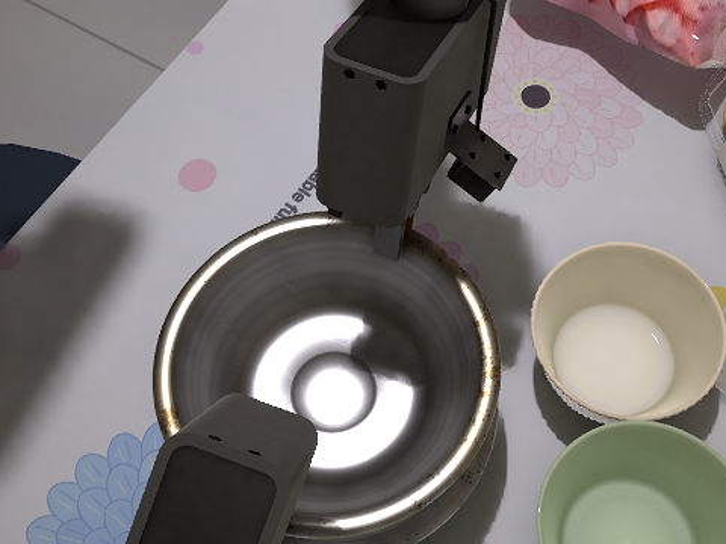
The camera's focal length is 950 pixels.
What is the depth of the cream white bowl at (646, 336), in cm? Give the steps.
Real span ≈ 11.5 cm
Edge pixels: (586, 247), (671, 416)
Span in the image = √((671 − 586)² + (416 − 247)²) = 189 px
Distance = focal length × real span / span in the image = 950 × 11.5 / 189 = 57.8 cm
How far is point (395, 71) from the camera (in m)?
0.390
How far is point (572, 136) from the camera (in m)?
0.690
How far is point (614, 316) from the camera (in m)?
0.617
